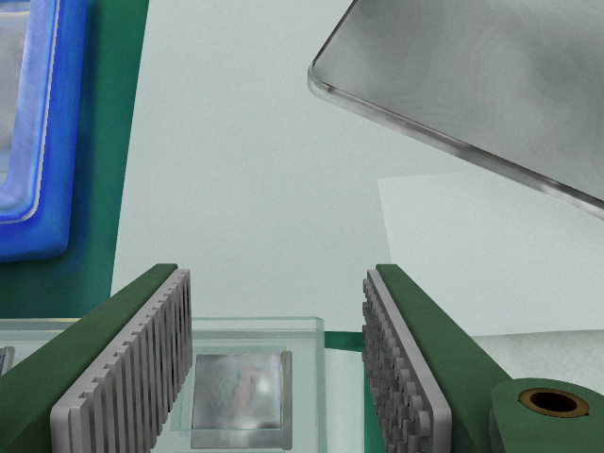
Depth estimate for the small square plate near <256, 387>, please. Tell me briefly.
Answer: Roughly 6.7 inches from the viewpoint.
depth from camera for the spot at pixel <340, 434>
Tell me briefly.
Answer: Somewhere near 7.9 inches.
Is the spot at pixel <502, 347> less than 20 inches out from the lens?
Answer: Yes
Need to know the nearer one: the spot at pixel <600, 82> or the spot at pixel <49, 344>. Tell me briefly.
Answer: Closer: the spot at pixel <49, 344>
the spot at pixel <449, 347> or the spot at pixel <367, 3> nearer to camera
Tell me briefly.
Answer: It looks like the spot at pixel <449, 347> is nearer.
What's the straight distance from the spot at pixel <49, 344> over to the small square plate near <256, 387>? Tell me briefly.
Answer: That's roughly 3.8 inches.
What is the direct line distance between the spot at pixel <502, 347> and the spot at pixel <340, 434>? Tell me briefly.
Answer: That's roughly 2.6 inches.
